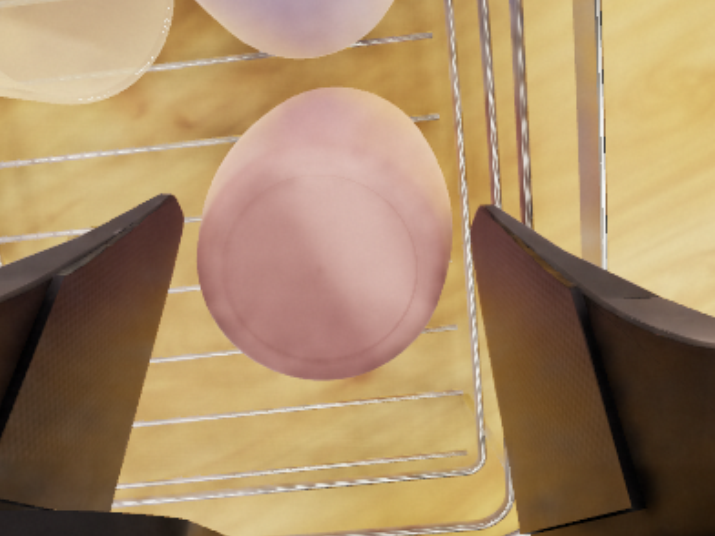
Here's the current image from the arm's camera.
> Depth reading at the pink cup at [362, 208]?
11.4 centimetres
> Depth reading at pixel [599, 92]?
12.6 centimetres
> Depth reading at pixel [290, 294]?
12.0 centimetres
